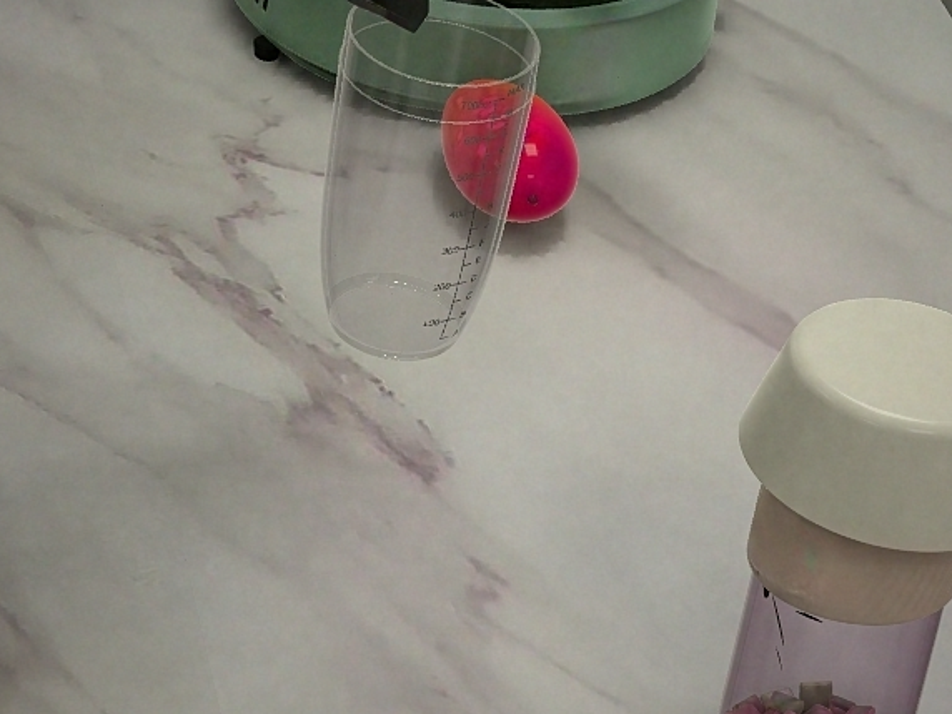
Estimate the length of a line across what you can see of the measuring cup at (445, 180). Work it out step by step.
Real size ≈ 8.3 cm
Endpoints: (326, 166), (512, 188)
Apparent size = √((512 - 326)² + (188 - 166)²) = 187 px
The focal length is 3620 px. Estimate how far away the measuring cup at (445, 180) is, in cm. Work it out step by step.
Distance = focal length · real size / apparent size = 3620 · 8.3 / 187 = 160.7 cm
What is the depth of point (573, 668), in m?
1.56
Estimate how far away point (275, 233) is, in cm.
181.5
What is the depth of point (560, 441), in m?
1.70
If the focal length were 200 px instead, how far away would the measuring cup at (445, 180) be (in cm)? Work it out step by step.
Distance = focal length · real size / apparent size = 200 · 8.3 / 187 = 8.9 cm
